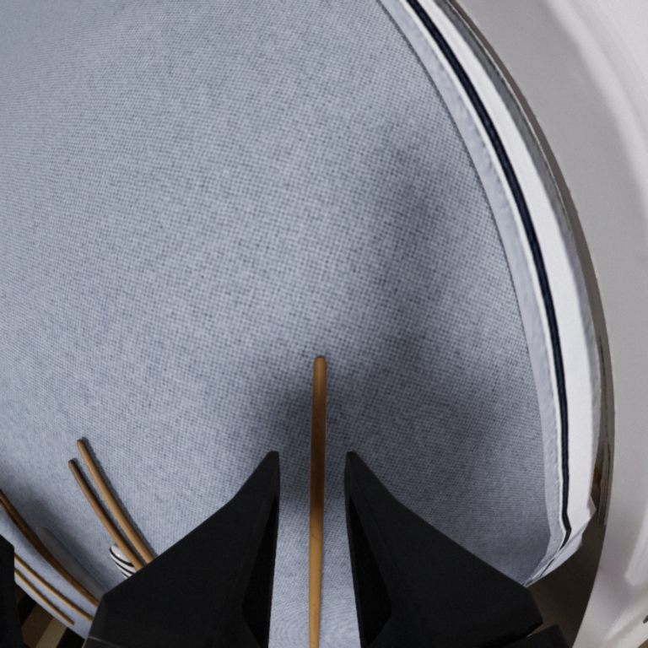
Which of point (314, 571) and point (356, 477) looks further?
point (314, 571)

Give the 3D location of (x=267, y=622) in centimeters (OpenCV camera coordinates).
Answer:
(-1.6, 8.4, 6.4)

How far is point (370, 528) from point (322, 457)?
50 mm

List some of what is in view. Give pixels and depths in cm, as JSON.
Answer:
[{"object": "brown wooden chopstick", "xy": [319, 403], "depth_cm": 10.7}]

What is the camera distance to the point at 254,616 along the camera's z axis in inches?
2.46

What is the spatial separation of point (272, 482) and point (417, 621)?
0.06 metres

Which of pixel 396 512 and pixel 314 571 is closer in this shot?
pixel 396 512

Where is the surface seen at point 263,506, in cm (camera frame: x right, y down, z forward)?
(-1.4, 4.3, 6.8)

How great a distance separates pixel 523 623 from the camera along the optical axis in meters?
0.03

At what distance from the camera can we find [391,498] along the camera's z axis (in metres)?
0.07

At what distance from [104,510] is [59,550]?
2.80 inches

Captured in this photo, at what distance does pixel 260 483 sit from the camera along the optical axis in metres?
0.08

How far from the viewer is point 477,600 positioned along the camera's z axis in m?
0.03

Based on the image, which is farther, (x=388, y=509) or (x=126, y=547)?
(x=126, y=547)

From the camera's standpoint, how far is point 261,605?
65 millimetres

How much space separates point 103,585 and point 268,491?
20.0 centimetres

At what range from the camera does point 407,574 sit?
42mm

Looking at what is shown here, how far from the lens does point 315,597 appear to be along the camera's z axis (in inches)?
5.03
